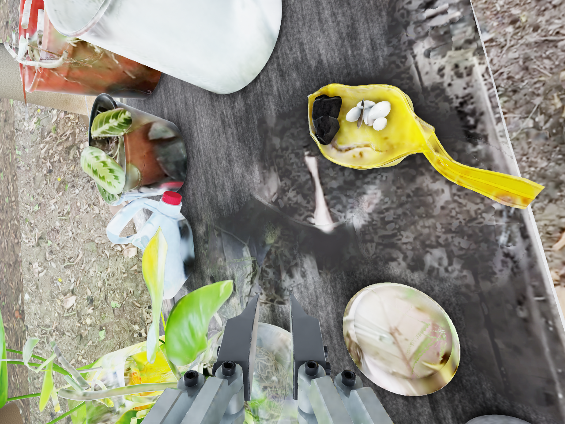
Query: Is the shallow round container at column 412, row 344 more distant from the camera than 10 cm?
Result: Yep
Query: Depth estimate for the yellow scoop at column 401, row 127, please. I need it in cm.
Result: 33.3 cm
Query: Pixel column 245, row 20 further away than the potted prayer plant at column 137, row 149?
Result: Nope
